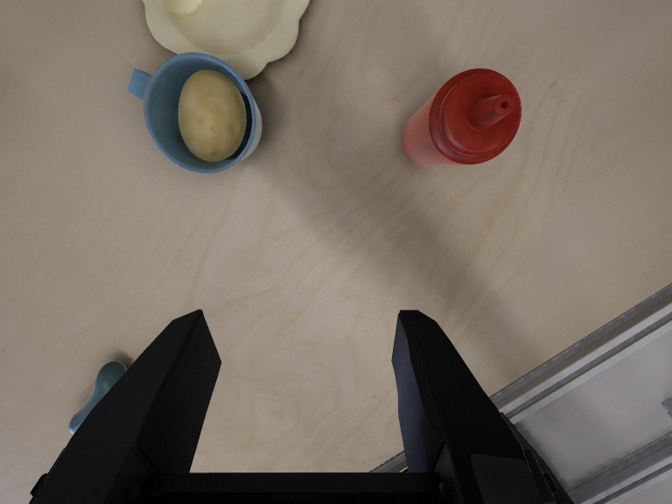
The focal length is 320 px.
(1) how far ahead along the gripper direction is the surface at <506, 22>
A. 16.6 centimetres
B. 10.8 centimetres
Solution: A.
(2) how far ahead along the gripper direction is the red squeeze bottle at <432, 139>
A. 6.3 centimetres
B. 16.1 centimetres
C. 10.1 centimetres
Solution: A.
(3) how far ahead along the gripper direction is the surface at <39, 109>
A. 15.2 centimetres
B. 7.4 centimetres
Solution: A.
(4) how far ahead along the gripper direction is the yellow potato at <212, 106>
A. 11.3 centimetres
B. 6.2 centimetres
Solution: A.
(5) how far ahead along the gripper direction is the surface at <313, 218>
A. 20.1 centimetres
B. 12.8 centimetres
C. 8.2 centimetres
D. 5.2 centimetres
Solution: B.
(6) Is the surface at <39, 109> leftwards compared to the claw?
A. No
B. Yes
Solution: B.
